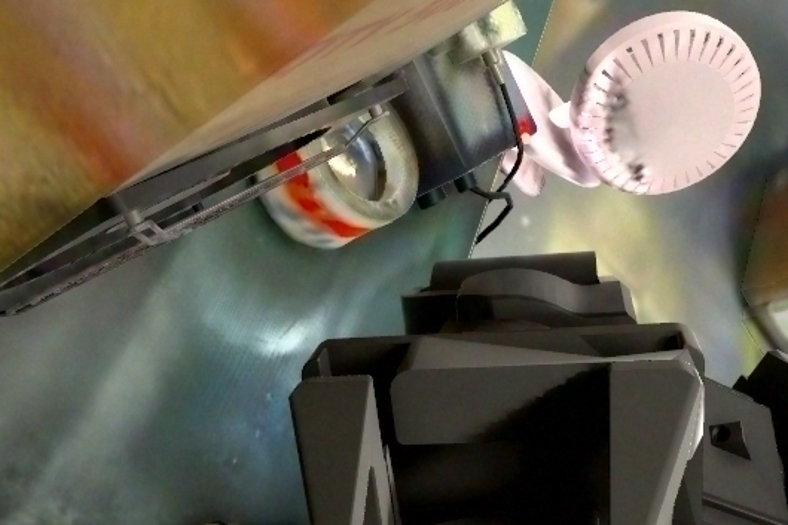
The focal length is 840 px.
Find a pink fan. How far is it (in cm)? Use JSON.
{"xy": [696, 113], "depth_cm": 56.8}
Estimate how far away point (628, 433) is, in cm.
17.3
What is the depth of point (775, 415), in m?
0.41
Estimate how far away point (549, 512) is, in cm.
22.2
